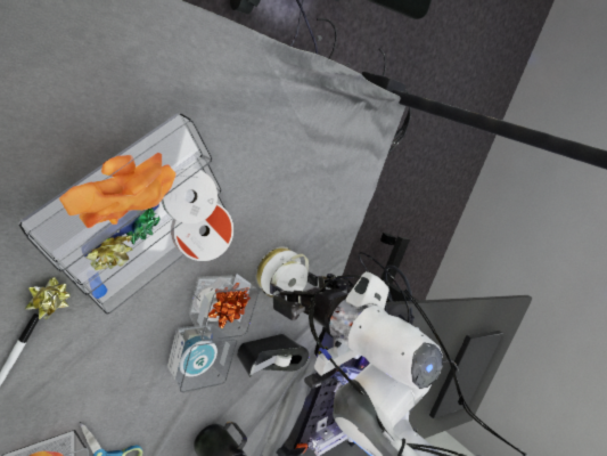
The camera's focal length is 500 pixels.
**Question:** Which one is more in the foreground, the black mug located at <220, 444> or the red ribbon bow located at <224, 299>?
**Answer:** The red ribbon bow, it seems.

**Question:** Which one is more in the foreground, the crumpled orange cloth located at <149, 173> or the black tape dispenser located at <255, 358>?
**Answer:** The crumpled orange cloth, it seems.

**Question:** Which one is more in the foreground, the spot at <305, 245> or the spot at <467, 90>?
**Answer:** The spot at <305, 245>, it seems.

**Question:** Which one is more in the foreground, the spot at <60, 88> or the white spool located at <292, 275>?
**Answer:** The spot at <60, 88>, it seems.

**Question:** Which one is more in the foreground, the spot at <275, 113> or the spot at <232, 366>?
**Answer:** The spot at <275, 113>, it seems.

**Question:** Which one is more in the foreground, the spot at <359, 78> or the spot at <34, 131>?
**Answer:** The spot at <34, 131>, it seems.

